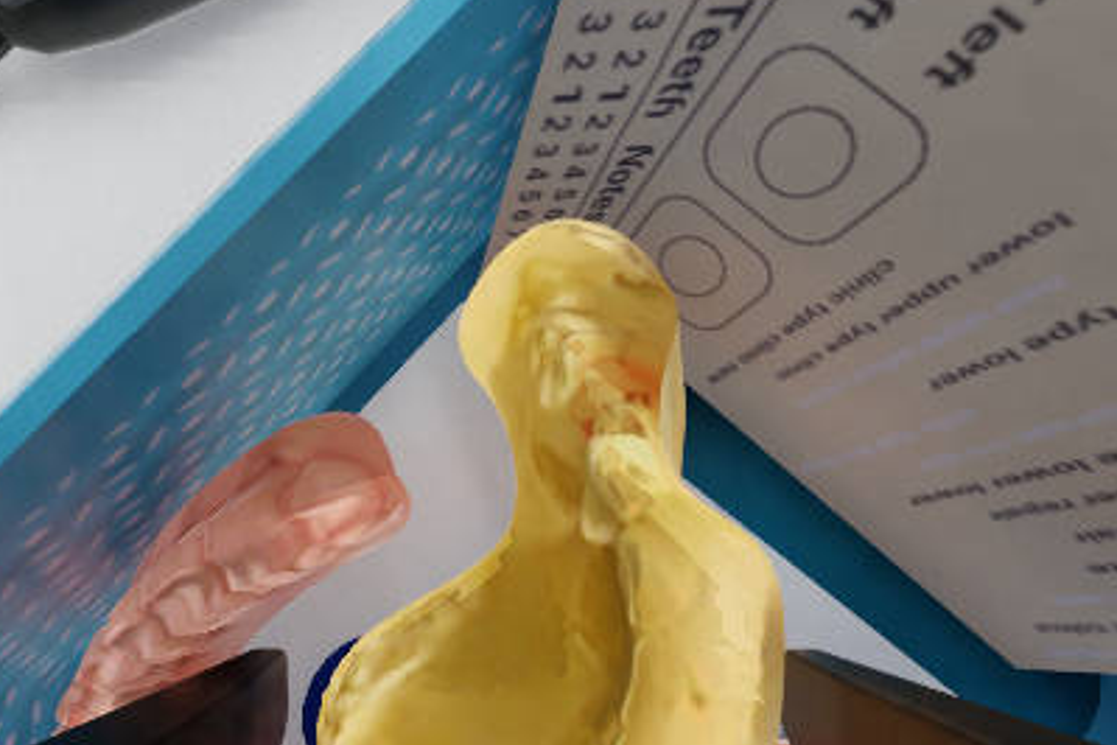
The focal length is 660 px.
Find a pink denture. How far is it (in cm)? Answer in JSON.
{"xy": [337, 469], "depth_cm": 6.9}
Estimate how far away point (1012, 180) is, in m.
0.062
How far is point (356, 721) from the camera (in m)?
0.077
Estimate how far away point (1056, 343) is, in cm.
6.9
